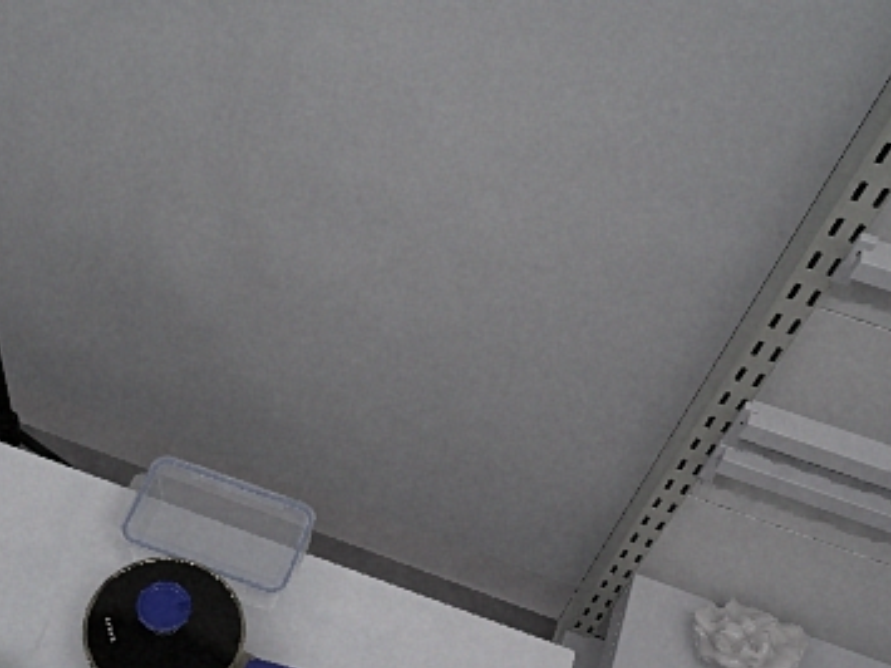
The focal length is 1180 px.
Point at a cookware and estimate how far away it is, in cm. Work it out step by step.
Position in the image: (136, 611)
Edges: (82, 631), (245, 631)
Span in pixels = 245 − 82 = 163 px
True span ≈ 16.2 cm
Depth = focal length × true span / span in pixels = 1180 × 16.2 / 163 = 117.3 cm
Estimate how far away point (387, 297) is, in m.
1.654
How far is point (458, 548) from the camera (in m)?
2.095
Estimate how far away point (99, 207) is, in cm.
172.4
